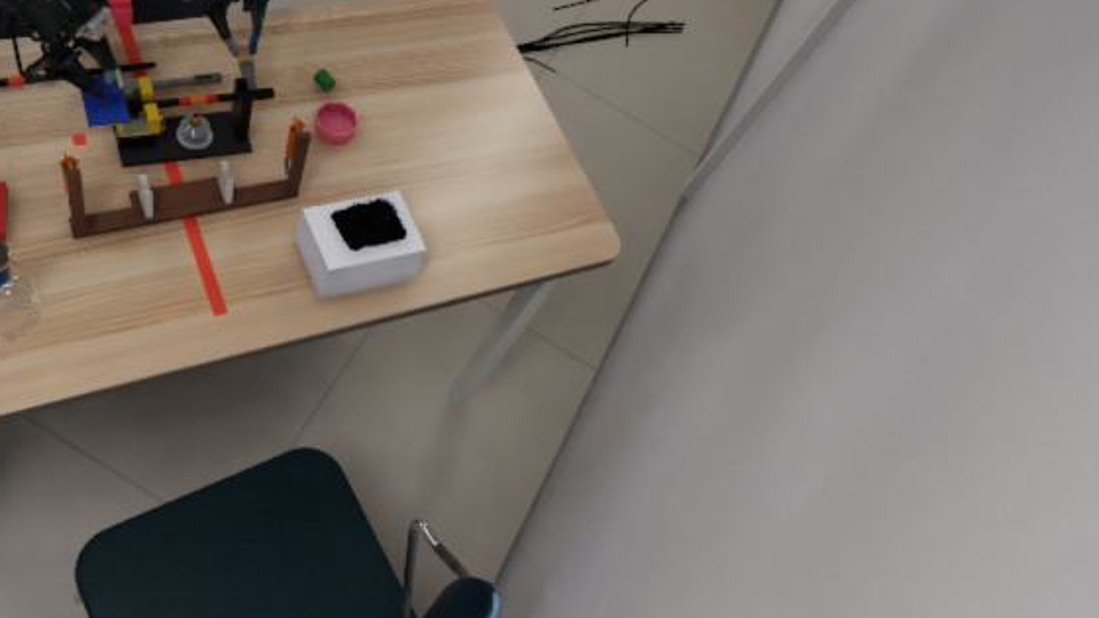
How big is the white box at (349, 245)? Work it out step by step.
Real size ~ 17.2 cm
Opposite edges: (302, 256), (417, 231)
Size in pixels = sqrt((417 - 302)**2 + (256 - 231)**2) = 118 px
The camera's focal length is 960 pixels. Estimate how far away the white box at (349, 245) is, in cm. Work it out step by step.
Depth = focal length * real size / size in pixels = 960 * 17.2 / 118 = 139.9 cm
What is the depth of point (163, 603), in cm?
148.7
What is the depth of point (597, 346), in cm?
233.9
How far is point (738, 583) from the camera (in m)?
0.879
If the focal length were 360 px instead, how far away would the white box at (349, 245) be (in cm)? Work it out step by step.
Depth = focal length * real size / size in pixels = 360 * 17.2 / 118 = 52.5 cm
